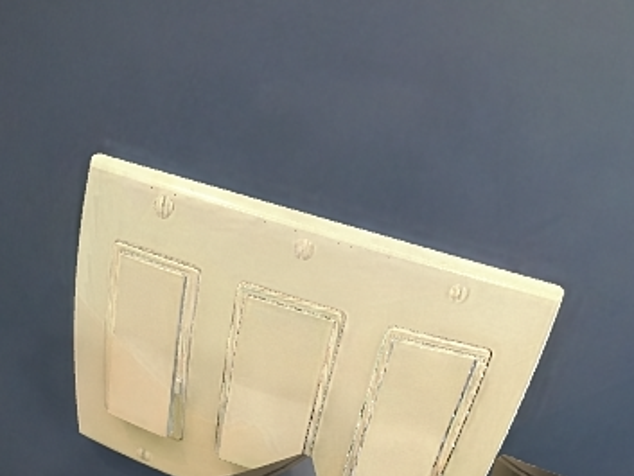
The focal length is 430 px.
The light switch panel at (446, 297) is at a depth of 0.117 m.
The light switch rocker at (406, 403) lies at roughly 0.122 m from the camera.
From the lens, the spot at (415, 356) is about 0.119 m away.
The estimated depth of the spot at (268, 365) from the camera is 0.128 m.
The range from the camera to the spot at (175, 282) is 0.128 m.
